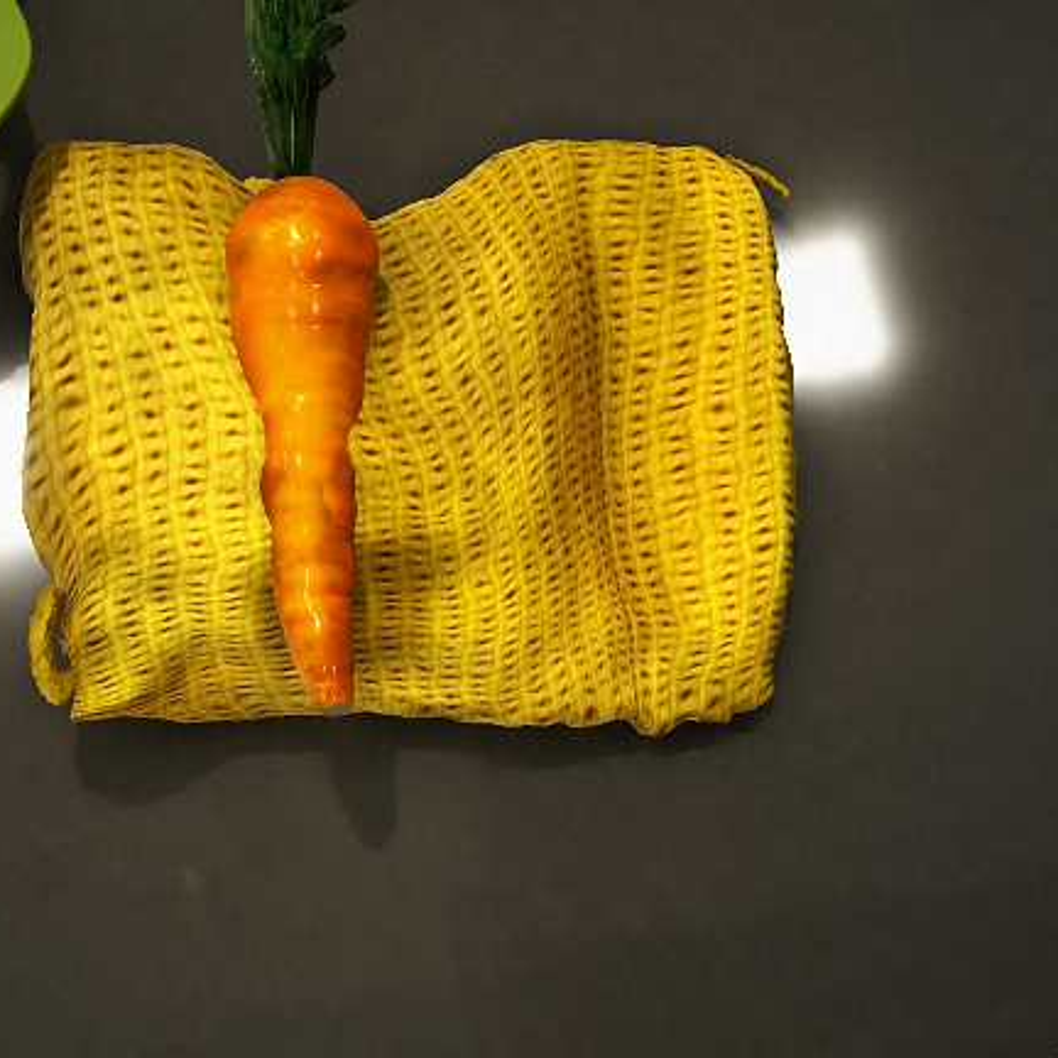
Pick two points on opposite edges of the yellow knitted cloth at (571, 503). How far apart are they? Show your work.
True size ~ 17.2 cm
Edges: (569, 727), (575, 142)
Apparent size = sqrt((575 - 569)**2 + (727 - 142)**2) = 585 px
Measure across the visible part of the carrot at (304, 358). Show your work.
True size ~ 3.2 cm
Edges: (238, 358), (366, 358)
Apparent size = 366 - 238 = 128 px
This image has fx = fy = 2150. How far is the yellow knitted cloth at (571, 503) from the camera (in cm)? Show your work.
Distance from the camera = focal length * true size / apparent size = 2150 * 17.2 / 585 = 63.2 cm
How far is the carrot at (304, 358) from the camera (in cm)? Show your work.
Distance from the camera = focal length * true size / apparent size = 2150 * 3.2 / 128 = 53.8 cm
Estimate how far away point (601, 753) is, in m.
0.604
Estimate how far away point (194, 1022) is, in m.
0.563
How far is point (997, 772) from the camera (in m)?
0.625
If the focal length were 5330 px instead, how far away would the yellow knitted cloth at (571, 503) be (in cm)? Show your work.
Distance from the camera = focal length * true size / apparent size = 5330 * 17.2 / 585 = 156.7 cm
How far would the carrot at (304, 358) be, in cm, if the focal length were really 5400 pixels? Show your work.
Distance from the camera = focal length * true size / apparent size = 5400 * 3.2 / 128 = 135.0 cm
